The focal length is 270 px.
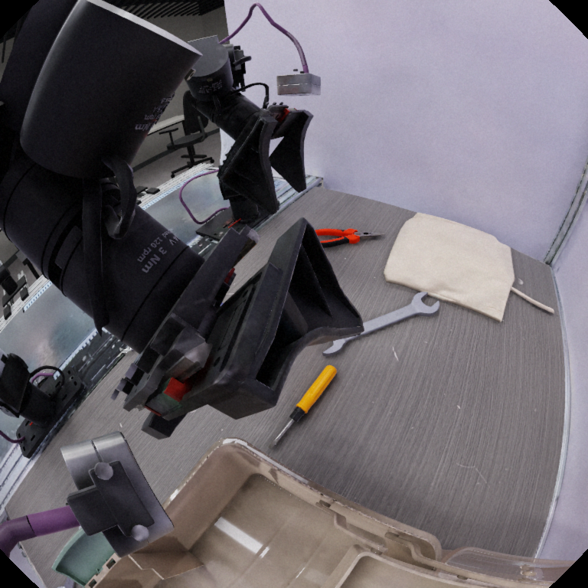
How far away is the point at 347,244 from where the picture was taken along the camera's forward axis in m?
0.549

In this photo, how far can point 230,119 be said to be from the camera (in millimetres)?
284

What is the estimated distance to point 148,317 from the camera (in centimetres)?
9.3

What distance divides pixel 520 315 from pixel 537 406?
184mm

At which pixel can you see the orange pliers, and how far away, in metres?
(347,234), 0.557 metres

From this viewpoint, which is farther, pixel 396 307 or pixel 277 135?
pixel 396 307

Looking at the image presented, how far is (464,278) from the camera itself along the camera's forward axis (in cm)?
44.2

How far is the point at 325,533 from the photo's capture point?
0.212m

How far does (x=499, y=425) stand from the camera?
265 mm

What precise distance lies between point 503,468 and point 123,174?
0.452 meters

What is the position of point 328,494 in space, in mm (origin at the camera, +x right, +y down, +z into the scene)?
(27, 158, 168)

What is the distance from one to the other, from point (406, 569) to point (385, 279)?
44.1cm

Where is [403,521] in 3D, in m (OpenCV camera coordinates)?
(0.126, 0.260, 0.210)

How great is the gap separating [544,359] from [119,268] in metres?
0.567

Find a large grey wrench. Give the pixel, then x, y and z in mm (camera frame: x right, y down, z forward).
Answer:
(381, 321), at (136, 42, 401)

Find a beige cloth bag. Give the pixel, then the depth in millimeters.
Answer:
(458, 280), 439 millimeters

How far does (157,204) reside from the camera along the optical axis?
796 millimetres

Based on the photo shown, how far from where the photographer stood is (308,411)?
0.322 m

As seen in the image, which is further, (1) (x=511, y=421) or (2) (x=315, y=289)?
(1) (x=511, y=421)

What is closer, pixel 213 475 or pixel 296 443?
pixel 213 475
